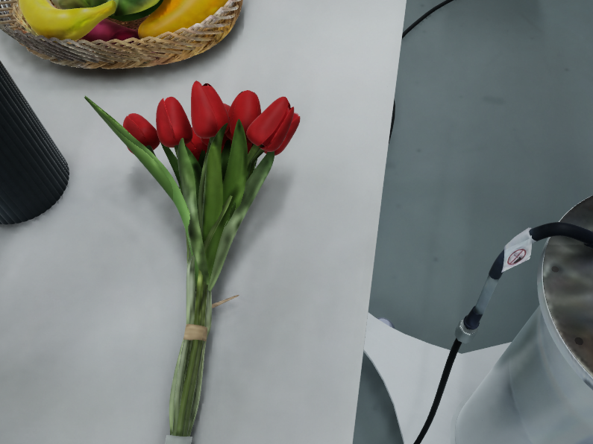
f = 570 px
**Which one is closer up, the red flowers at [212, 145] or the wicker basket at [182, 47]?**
red flowers

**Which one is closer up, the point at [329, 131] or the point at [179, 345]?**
point at [179, 345]

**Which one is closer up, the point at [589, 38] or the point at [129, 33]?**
point at [129, 33]

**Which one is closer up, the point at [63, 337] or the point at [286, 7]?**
point at [63, 337]

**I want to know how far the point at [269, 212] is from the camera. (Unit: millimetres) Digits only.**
558

